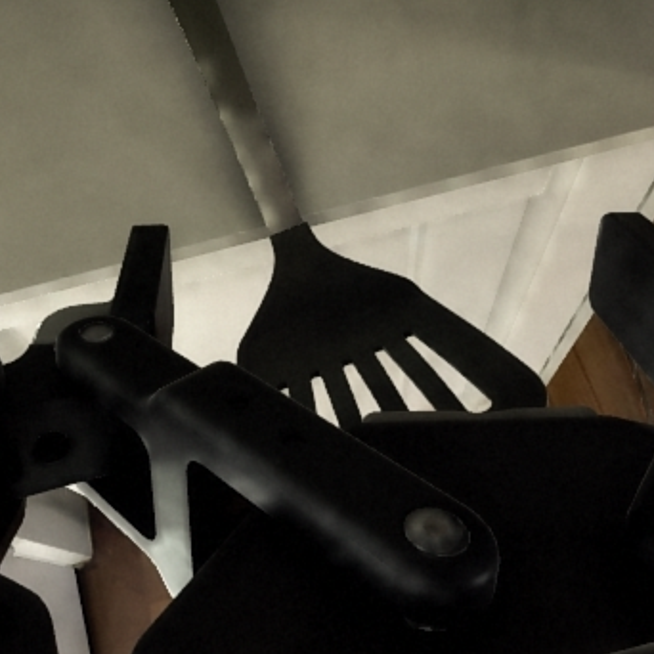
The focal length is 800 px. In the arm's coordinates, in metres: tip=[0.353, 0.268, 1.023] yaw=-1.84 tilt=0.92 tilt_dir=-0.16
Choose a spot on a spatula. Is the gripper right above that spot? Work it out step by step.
Spatula: pixel (335, 293)
Spot straight below the gripper: (377, 570)
Offset right in the image ≈ -0.011 m
Offset up in the image ≈ 0.028 m
Image right, in the arm's axes = (cos(yaw), sin(yaw)) = (cos(-1.84), sin(-1.84)) = (-0.266, -0.964)
Image up, in the arm's axes = (-sin(yaw), cos(yaw)) = (0.964, -0.266)
Move = offset right * image right + offset up * image up = -0.011 * (-0.266, -0.964) + 0.028 * (0.964, -0.266) = (0.030, 0.003) m
Goal = tip + move = (0.353, 0.268) + (0.030, 0.003) = (0.383, 0.271) m
Length of the move = sqrt(0.030^2 + 0.003^2) = 0.030 m
Lined up (within 0.02 m)? 0.030 >= 0.02, so no
